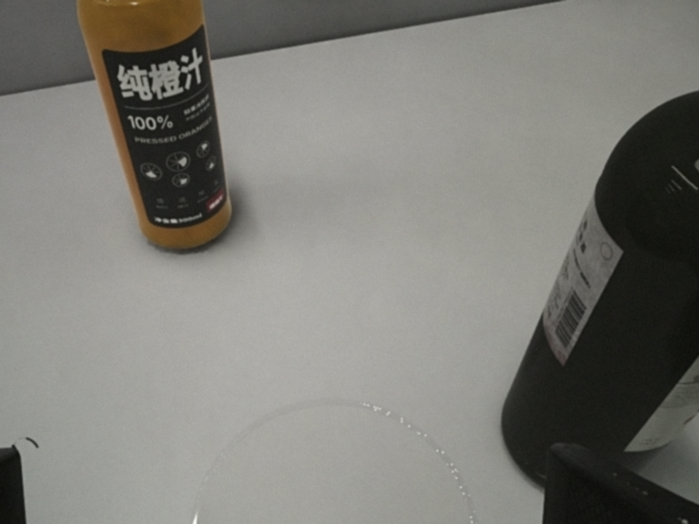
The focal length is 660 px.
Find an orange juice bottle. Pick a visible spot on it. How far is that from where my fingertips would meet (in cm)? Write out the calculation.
Where the fingertips would meet: at (281, 489), depth: about 12.8 cm
Orange juice bottle: at (188, 188), depth: about 33.2 cm
Ahead = object depth - fingertip depth = 33.2 - 12.8 = 20.4 cm
Right of the fingertips: about -5.6 cm
Down from the fingertips: about -8.1 cm
Total distance = sqrt(ahead^2 + right^2 + down^2) = sqrt(20.4^2 + (-5.6)^2 + (-8.1)^2) = 22.7 cm
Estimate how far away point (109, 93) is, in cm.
29.3
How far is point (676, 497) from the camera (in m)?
0.097
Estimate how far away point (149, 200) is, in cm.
33.8
